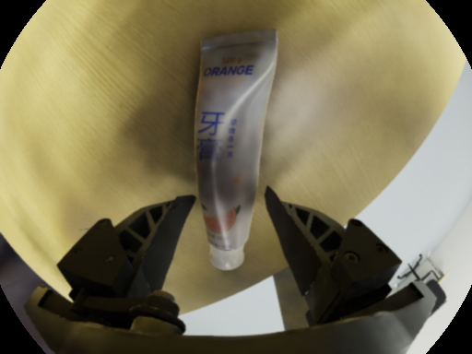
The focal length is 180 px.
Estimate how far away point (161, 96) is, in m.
0.108
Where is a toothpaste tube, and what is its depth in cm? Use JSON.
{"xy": [238, 111], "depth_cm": 9.1}
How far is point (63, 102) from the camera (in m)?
0.097
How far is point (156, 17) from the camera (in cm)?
8.1
